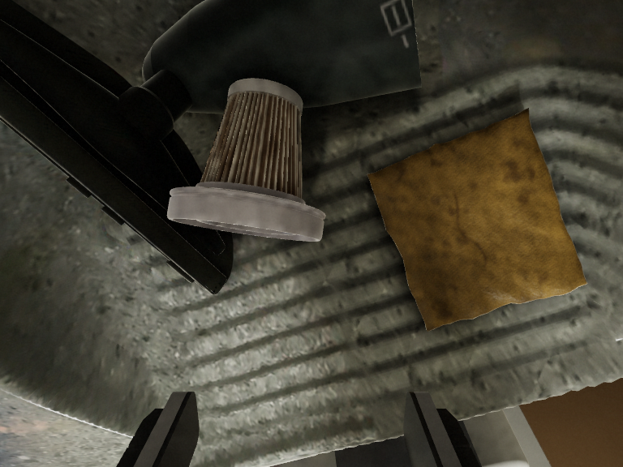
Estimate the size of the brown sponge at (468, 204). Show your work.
Real size ~ 12.6 cm
Endpoints: (447, 142), (504, 305)
Size in the image = sqrt((504 - 447)**2 + (305 - 142)**2) = 173 px
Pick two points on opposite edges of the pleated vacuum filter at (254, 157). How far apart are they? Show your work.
Real size ~ 10.9 cm
Endpoints: (243, 233), (266, 79)
Size in the image = sqrt((266 - 243)**2 + (233 - 79)**2) = 156 px
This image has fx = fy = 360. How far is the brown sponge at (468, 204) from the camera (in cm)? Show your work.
Distance from the camera = focal length * real size / size in the image = 360 * 12.6 / 173 = 26.2 cm
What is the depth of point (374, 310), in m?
0.30
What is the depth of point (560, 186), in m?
0.27
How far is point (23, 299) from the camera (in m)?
0.27
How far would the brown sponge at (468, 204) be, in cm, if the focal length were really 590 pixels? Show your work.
Distance from the camera = focal length * real size / size in the image = 590 * 12.6 / 173 = 43.0 cm
